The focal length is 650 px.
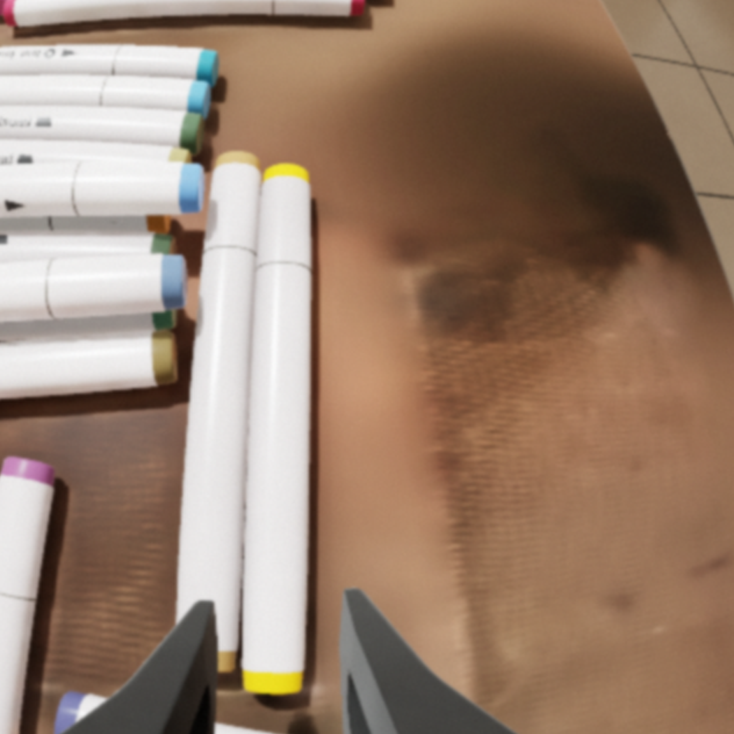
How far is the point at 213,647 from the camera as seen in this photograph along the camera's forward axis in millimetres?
100

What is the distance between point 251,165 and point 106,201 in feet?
0.15

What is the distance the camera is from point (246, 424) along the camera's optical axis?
167mm

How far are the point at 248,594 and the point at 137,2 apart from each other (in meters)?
0.22

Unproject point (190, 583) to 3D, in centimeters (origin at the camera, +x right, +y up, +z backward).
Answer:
(-4.2, -5.3, -14.7)

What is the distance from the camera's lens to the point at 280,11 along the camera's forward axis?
0.758 ft

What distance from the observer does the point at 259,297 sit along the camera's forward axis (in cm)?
17.7

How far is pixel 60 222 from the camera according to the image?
0.584 feet

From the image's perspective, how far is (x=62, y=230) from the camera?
17.7 centimetres

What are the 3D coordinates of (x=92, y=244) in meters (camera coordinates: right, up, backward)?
(-0.079, 0.035, -0.174)

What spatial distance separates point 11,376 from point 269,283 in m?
0.08

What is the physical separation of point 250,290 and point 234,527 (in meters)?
0.07

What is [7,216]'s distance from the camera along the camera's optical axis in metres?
0.17

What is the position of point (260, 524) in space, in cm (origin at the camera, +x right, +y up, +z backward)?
(-2.5, -3.9, -15.4)

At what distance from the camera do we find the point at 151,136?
193mm

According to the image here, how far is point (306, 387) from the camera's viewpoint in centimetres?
17.1
